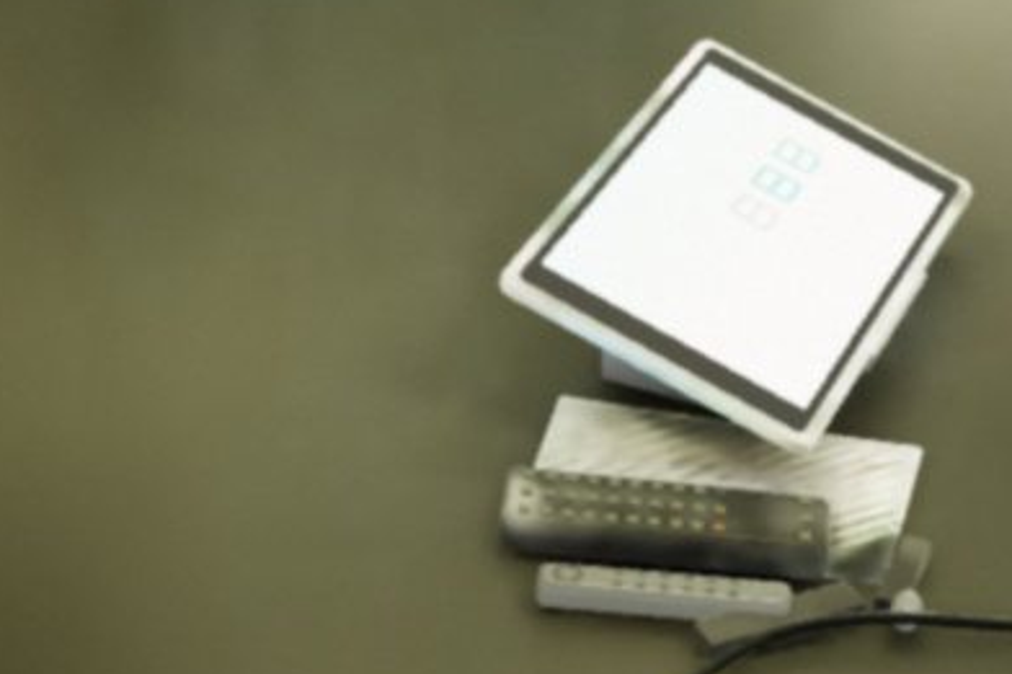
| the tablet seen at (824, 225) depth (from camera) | 1.4 m. |
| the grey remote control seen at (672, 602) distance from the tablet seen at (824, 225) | 0.3 m. |
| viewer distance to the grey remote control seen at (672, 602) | 1.2 m. |
